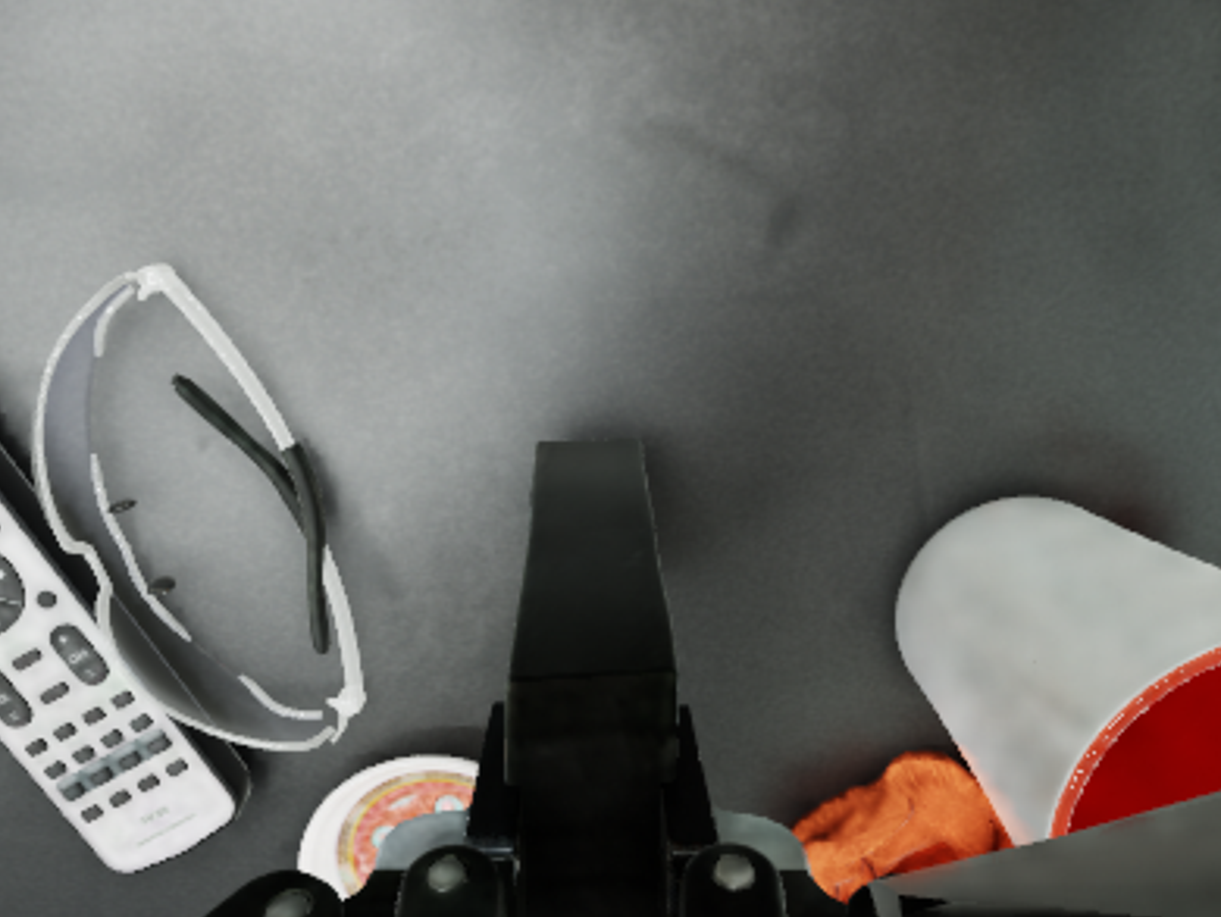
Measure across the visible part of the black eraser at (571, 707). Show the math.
Real size: about 2.5 cm
Opposite edges: (504, 707), (678, 707)
Apparent size = 678 - 504 = 174 px
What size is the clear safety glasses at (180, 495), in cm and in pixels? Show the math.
Real size: about 14.1 cm
Opposite edges: (90, 300), (299, 751)
Apparent size = sqrt((299 - 90)^2 + (751 - 300)^2) = 497 px
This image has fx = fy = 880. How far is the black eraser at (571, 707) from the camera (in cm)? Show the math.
Distance from the camera = focal length * real size / apparent size = 880 * 2.5 / 174 = 12.6 cm
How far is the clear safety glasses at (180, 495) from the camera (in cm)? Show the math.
Distance from the camera = focal length * real size / apparent size = 880 * 14.1 / 497 = 25.0 cm
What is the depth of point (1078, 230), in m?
0.249
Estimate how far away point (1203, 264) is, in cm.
25.2
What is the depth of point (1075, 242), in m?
0.250
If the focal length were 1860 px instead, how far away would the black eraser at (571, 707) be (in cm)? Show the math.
Distance from the camera = focal length * real size / apparent size = 1860 * 2.5 / 174 = 26.7 cm
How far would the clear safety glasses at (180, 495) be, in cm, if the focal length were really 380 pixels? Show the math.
Distance from the camera = focal length * real size / apparent size = 380 * 14.1 / 497 = 10.8 cm
